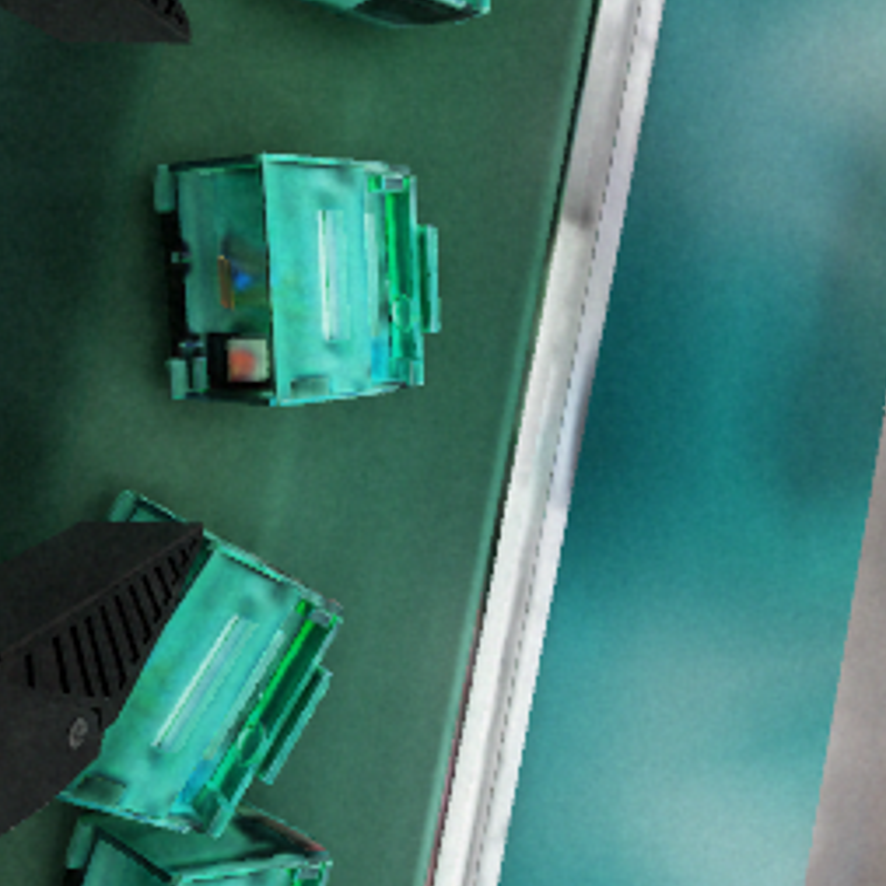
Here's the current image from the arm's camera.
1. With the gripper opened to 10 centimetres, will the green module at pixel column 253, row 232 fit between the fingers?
Yes.
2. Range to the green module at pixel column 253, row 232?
About 23.5 centimetres.
